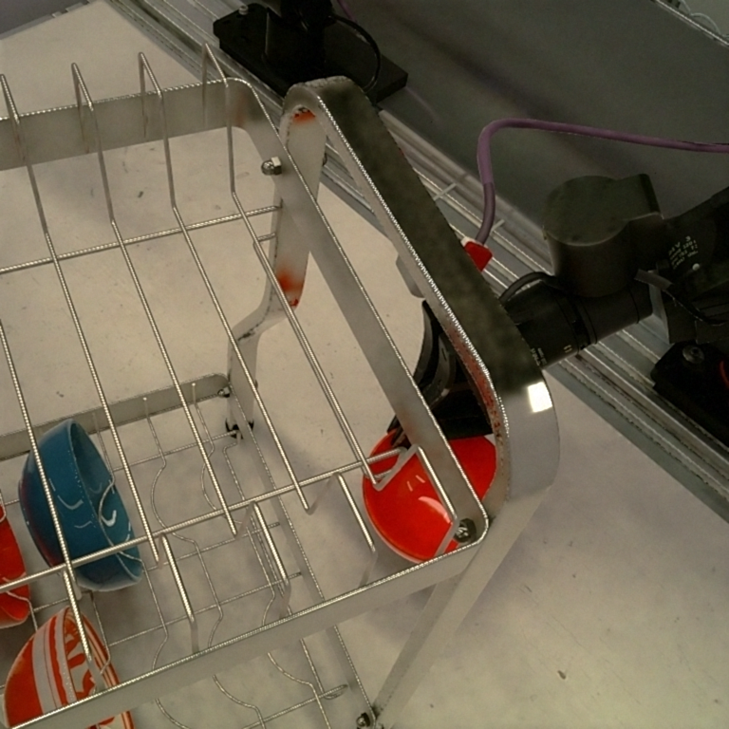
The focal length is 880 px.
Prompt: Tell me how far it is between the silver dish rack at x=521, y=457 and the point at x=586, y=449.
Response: about 0.51 meters

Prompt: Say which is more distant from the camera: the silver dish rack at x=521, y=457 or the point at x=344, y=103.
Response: the point at x=344, y=103

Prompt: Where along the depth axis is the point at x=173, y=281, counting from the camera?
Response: about 0.81 meters

